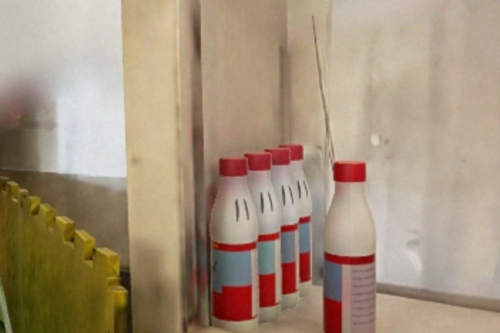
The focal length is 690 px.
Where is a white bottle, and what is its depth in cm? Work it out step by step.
Location: (346, 222)
Edges: (323, 269), (375, 269)
Size in pixels = 375 - 323 = 52 px
Actual size ≈ 3.9 cm
Distance from the camera = focal length · actual size / size in pixels = 690 · 3.9 / 52 = 51.8 cm
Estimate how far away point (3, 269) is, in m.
0.860
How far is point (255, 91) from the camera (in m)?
0.664
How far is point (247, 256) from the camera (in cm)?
57.2
